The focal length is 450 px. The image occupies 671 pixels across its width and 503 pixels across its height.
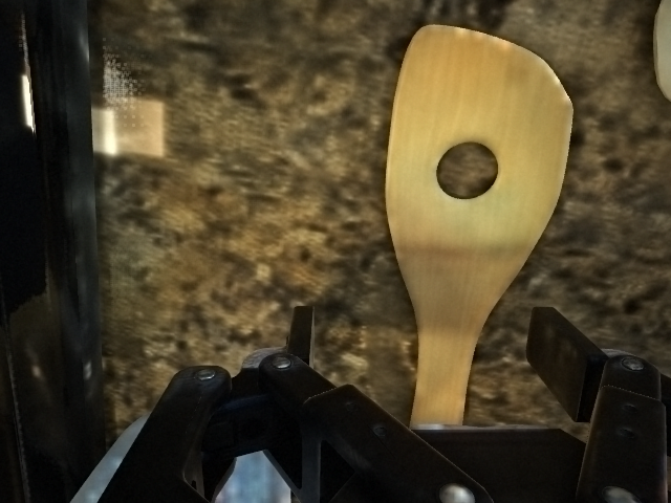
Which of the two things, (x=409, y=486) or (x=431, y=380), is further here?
(x=431, y=380)

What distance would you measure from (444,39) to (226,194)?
87 mm

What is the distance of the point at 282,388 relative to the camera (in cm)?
10.4

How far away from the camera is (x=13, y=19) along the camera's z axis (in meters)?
0.124

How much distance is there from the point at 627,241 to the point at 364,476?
0.468 feet

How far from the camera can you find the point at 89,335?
171 millimetres

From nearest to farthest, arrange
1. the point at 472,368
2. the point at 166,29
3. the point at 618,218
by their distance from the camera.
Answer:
1. the point at 166,29
2. the point at 618,218
3. the point at 472,368

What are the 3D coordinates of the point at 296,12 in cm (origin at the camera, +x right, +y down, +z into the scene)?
(-1.2, -7.4, 13.7)

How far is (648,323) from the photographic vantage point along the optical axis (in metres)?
0.180

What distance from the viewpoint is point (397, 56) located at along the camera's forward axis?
14.2 cm

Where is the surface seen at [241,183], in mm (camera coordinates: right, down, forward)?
(-33, -24, 158)

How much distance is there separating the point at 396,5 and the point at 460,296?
0.101m

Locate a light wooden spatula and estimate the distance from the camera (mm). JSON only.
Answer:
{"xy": [479, 254], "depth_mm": 162}

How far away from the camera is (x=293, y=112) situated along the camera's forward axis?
14.9 cm

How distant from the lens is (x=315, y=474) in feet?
0.310

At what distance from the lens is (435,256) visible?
0.162m

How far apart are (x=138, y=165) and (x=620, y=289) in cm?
18.6

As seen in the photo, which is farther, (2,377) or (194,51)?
(2,377)
